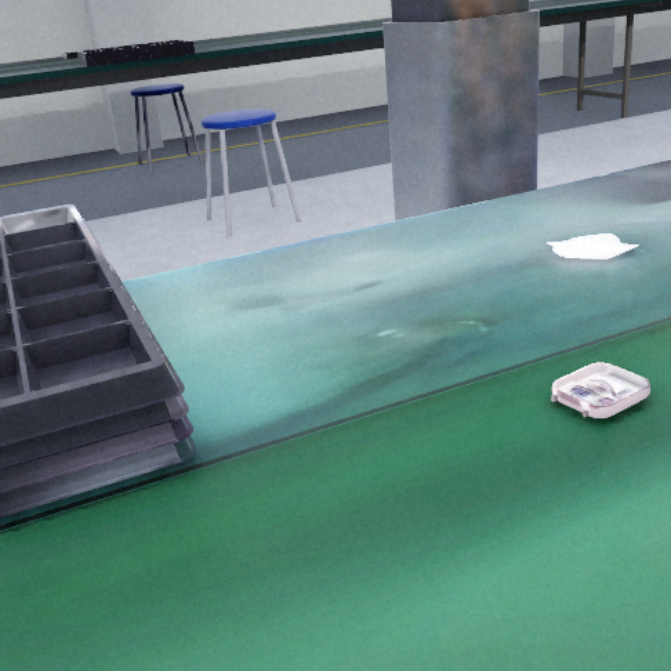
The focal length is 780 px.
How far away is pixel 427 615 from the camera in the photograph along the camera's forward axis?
0.299m

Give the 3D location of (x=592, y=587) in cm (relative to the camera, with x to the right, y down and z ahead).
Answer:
(10.1, 9.9, 30.4)

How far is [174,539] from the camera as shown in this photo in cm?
35.6

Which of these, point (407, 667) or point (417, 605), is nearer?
point (407, 667)

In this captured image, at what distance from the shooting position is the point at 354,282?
0.639 meters

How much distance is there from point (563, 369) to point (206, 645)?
27.4 centimetres

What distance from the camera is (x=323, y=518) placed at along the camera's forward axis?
360 mm

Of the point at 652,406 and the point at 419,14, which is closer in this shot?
the point at 652,406

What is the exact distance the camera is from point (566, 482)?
36.7 centimetres

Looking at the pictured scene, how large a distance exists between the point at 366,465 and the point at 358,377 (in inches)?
3.85

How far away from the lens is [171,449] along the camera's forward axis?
41.2 cm

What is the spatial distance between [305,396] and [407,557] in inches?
6.18

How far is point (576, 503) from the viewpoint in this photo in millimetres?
352

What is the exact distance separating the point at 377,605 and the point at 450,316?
0.936ft

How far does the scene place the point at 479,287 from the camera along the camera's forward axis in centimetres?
60.2

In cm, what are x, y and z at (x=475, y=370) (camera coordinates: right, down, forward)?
(8.7, 2.2, 47.8)

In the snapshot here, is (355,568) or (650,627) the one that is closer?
(650,627)
